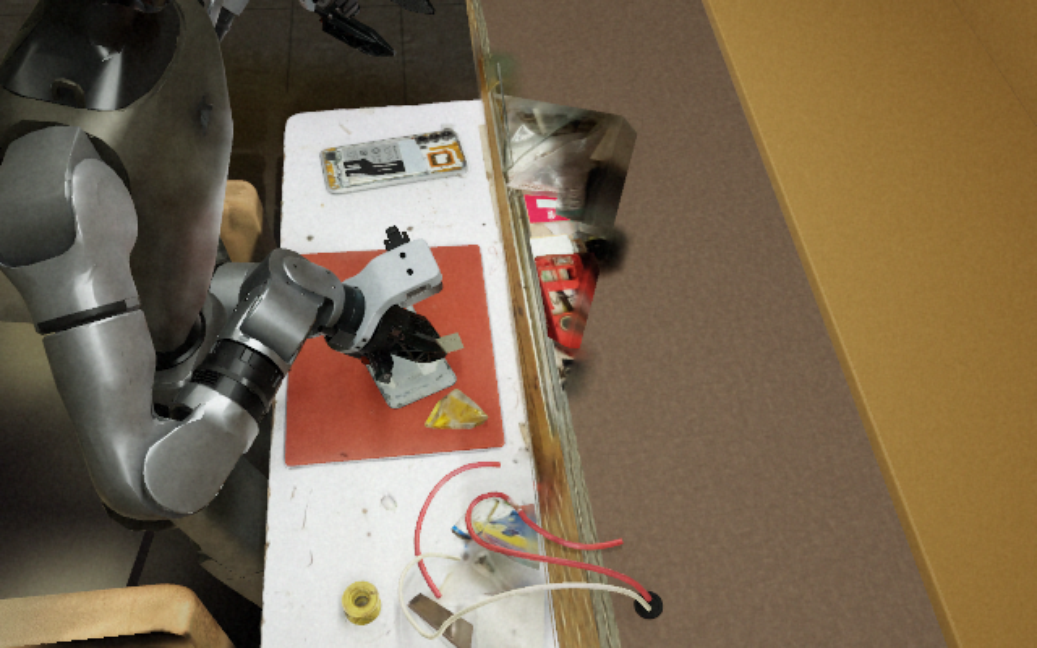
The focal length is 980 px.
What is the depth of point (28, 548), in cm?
119.7
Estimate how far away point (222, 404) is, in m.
0.688
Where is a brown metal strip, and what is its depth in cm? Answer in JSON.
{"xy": [436, 618], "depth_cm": 80.7}
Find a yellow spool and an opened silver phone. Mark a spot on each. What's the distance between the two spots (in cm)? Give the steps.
Yellow spool: at (360, 595), depth ≈ 81.4 cm
Opened silver phone: at (357, 172), depth ≈ 113.5 cm
Gap across the image ≈ 40.6 cm
Depth gap = 113.5 - 81.4 = 32.1 cm
Distance = √(gap across the image² + depth gap²) = √(40.6² + 32.1²) = 51.8 cm
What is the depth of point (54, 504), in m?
1.234
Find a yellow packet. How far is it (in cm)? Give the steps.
Pixel: (456, 407)
Opposite edges: (444, 429), (473, 400)
Size in the image = √((473 - 444)² + (429 - 400)²) = 41 px
True size ≈ 4.0 cm
Distance from the camera = focal length · true size / size in the image = 980 · 4.0 / 41 = 95.6 cm
